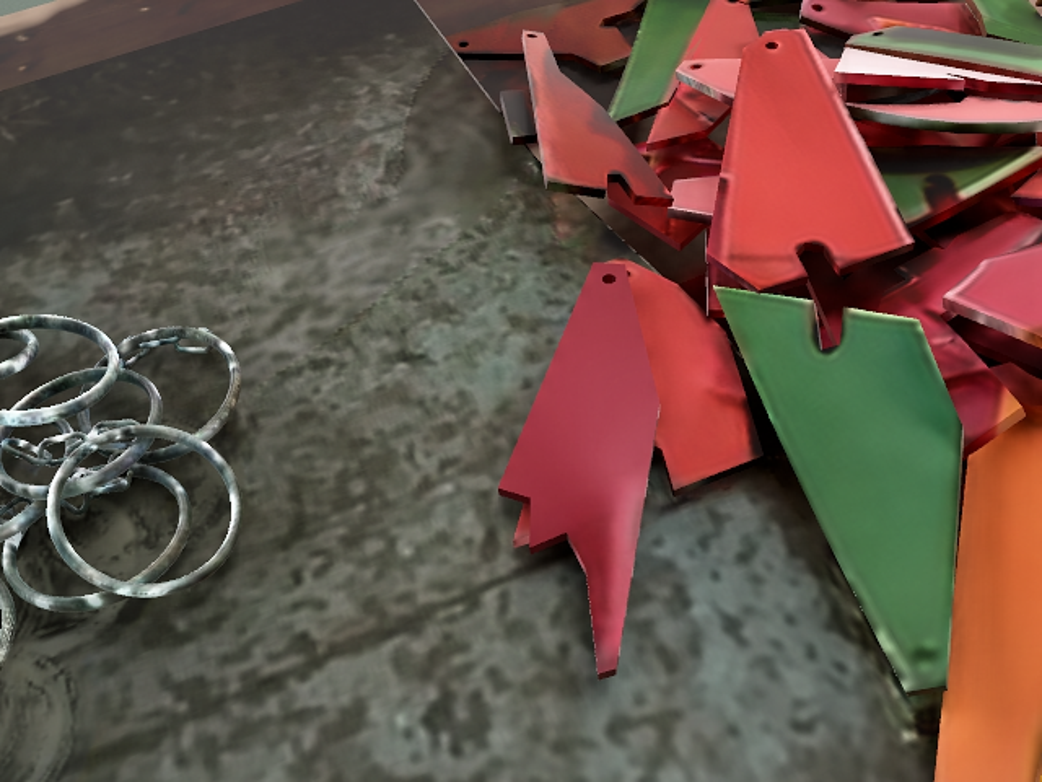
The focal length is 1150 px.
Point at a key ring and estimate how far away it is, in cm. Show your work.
Position in the image: (98, 432)
Endpoints: (47, 523), (240, 490)
Span in pixels = √((240 - 47)² + (523 - 490)²) = 196 px
Real span ≈ 2.7 cm
Depth = focal length × real span / span in pixels = 1150 × 2.7 / 196 = 15.8 cm
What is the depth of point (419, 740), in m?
0.147
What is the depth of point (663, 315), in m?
0.187
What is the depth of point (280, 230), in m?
0.214
